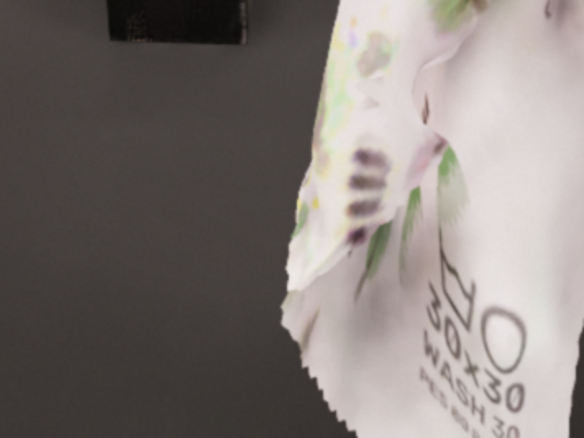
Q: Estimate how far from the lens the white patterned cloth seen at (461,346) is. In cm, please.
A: around 26.7 centimeters
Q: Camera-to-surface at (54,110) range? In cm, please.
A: around 53.7 centimeters
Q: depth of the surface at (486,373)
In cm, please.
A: around 26.5 centimeters
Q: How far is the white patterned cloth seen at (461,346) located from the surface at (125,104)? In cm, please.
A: around 29.0 centimeters
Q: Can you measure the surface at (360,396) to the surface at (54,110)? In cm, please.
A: around 27.3 centimeters
